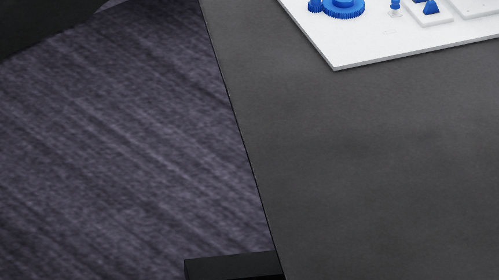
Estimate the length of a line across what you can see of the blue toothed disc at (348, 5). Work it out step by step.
Actual size: about 6.1 cm
Edge pixels: (322, 5), (364, 5)
Apparent size = 364 - 322 = 42 px
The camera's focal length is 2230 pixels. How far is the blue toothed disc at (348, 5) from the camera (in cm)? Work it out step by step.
Distance from the camera = focal length * actual size / apparent size = 2230 * 6.1 / 42 = 323.9 cm
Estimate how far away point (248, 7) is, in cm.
323.5
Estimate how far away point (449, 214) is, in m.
2.818
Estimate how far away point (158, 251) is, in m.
3.963
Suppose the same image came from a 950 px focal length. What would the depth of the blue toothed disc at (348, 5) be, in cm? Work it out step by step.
Distance from the camera = focal length * actual size / apparent size = 950 * 6.1 / 42 = 138.0 cm
